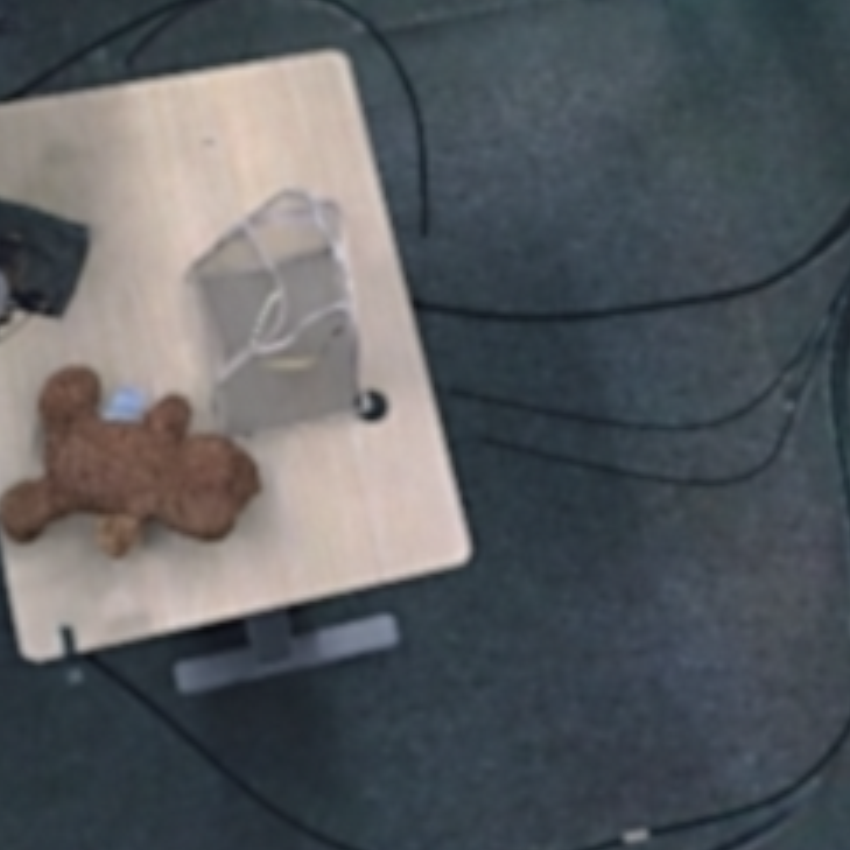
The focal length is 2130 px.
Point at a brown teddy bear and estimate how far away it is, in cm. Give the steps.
Location: (222, 480)
Edge pixels: (42, 452), (243, 514)
Size in pixels = sqrt((243 - 42)^2 + (514 - 452)^2) = 210 px
True size: about 26.8 cm
Distance from the camera = focal length * true size / size in pixels = 2130 * 26.8 / 210 = 271.8 cm
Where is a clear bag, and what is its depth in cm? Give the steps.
Location: (285, 260)
Edge pixels: (258, 208), (298, 426)
Size in pixels = sqrt((298 - 258)^2 + (426 - 208)^2) = 222 px
True size: about 29.9 cm
Distance from the camera = focal length * true size / size in pixels = 2130 * 29.9 / 222 = 286.9 cm
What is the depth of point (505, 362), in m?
3.650
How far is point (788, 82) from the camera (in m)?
3.902
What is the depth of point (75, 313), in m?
2.926
